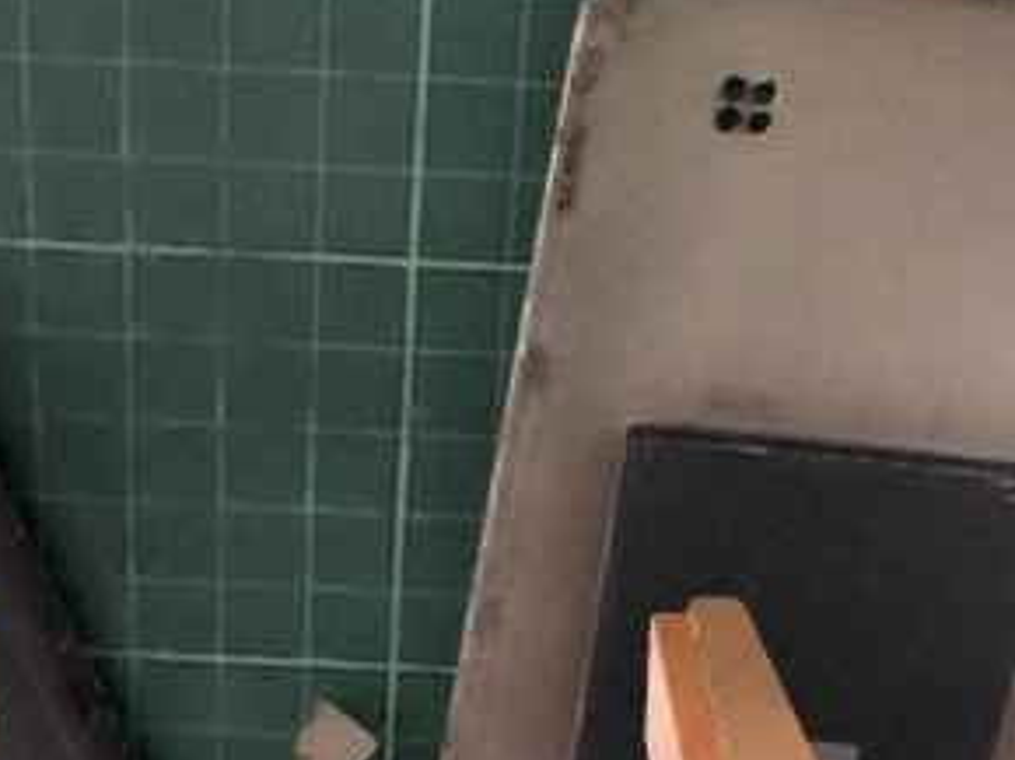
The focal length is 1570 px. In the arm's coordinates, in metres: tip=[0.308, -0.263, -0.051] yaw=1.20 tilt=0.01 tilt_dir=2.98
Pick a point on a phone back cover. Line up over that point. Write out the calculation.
Phone back cover: at (883, 239)
Spot straight below the gripper: (358, 421)
Error right in the picture ≈ 0.055 m
Error up in the picture ≈ 0.022 m
Picture right, in the arm's axes = (cos(yaw), sin(yaw)) = (cos(1.20), sin(1.20)) = (0.362, 0.932)
Picture up, in the arm's axes = (-sin(yaw), cos(yaw)) = (-0.932, 0.362)
Move = error right * picture right + error up * picture up = 0.055 * (0.362, 0.932) + 0.022 * (-0.932, 0.362) = (-0.001, 0.059) m
New position = tip + move = (0.308, -0.263) + (-0.001, 0.059) = (0.307, -0.204) m
Distance to move = sqrt((-0.001)^2 + 0.059^2) = 0.059 m
Lined up before the move (within 0.02 m)? 0.059 >= 0.02, so no
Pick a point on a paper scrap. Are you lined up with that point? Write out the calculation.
Paper scrap: at (341, 751)
Spot straight below the gripper: (358, 421)
Error right in the picture ≈ -0.003 m
Error up in the picture ≈ -0.040 m
Picture right, in the arm's axes = (cos(yaw), sin(yaw)) = (cos(1.20), sin(1.20)) = (0.362, 0.932)
Picture up, in the arm's axes = (-sin(yaw), cos(yaw)) = (-0.932, 0.362)
Move = error right * picture right + error up * picture up = -0.003 * (0.362, 0.932) + (-0.040) * (-0.932, 0.362) = (0.036, -0.017) m
New position = tip + move = (0.308, -0.263) + (0.036, -0.017) = (0.344, -0.280) m
Distance to move = sqrt(0.036^2 + (-0.017)^2) = 0.040 m
Lined up (within 0.02 m)? 0.040 >= 0.02, so no
